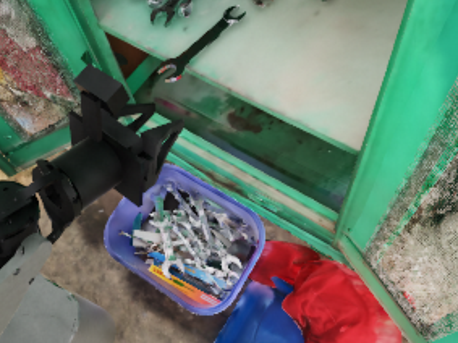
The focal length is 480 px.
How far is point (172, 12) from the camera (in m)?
0.75
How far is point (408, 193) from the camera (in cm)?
50.0
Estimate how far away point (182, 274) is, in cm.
94.4
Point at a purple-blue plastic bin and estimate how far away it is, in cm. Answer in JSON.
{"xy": [125, 254], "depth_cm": 99.7}
